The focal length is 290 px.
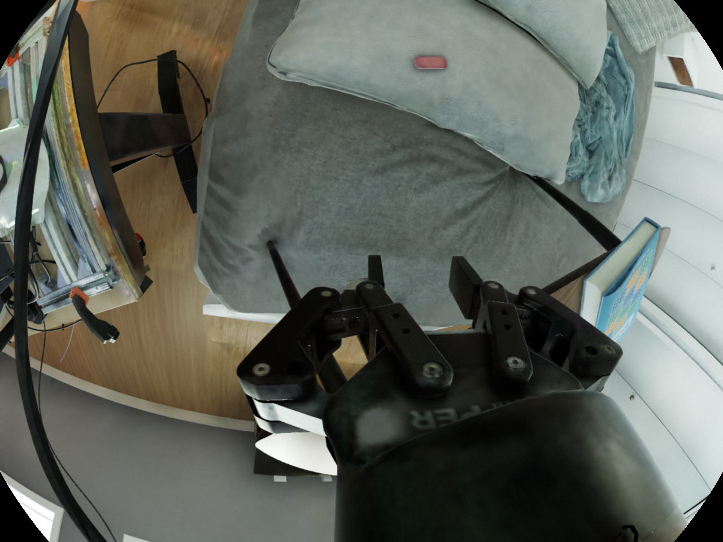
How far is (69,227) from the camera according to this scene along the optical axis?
0.925 ft

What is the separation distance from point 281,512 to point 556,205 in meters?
2.07

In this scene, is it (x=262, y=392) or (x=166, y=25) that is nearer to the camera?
(x=262, y=392)

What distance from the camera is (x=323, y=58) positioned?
14.33 inches

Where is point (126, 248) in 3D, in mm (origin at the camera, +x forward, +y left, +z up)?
(399, 434, 41)

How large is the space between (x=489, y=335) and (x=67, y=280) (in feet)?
2.01

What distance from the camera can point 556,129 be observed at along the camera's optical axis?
48.5cm

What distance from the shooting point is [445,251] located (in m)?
0.80

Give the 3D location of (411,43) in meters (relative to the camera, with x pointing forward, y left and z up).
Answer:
(0.351, -0.080, 0.366)

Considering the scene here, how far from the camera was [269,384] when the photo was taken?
0.234 feet

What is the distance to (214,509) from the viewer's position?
42.64 inches

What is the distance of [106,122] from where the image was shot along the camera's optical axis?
0.34 meters

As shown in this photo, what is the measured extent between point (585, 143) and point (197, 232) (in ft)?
4.02

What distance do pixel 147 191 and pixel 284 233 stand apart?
821mm

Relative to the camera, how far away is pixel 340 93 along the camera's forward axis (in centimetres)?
51.9

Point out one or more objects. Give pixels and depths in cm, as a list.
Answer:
- grey pillow [485,83]: 40.1 cm
- blue book [612,280]: 23.9 cm

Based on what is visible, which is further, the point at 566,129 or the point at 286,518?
the point at 286,518

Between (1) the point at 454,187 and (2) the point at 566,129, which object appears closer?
(2) the point at 566,129
